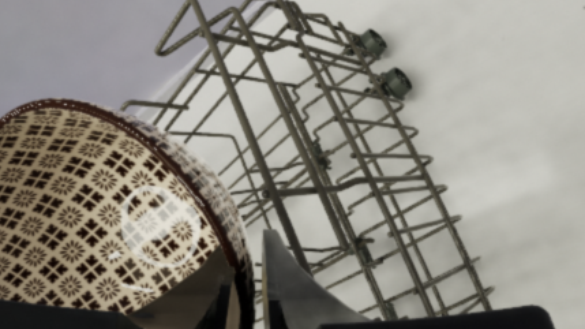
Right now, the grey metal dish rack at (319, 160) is 12.7 in from the gripper tips.
